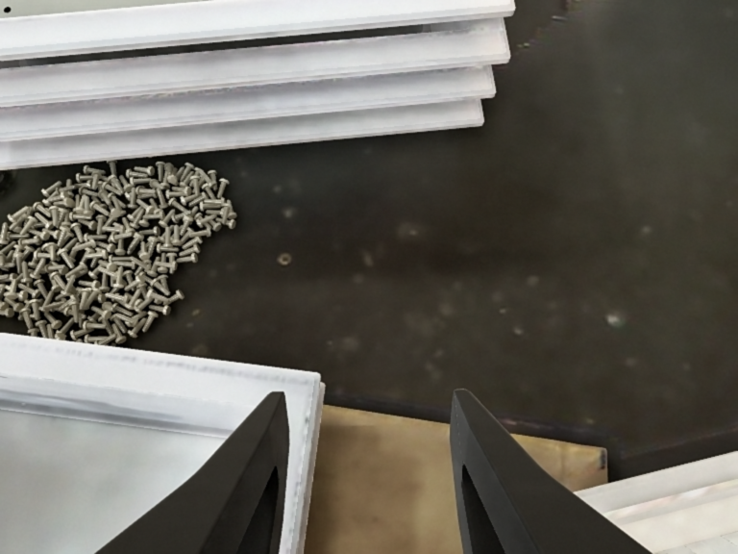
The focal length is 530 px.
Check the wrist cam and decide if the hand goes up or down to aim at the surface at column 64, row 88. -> up
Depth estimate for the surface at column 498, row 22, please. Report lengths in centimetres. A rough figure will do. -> 18
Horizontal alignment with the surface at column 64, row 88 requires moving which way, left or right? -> left
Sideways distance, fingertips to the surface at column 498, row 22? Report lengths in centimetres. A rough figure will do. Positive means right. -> 5
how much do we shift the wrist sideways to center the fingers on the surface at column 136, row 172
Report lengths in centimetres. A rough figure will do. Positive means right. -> -10
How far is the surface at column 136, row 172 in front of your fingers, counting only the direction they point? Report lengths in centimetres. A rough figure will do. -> 15
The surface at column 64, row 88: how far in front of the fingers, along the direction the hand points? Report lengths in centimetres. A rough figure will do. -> 10
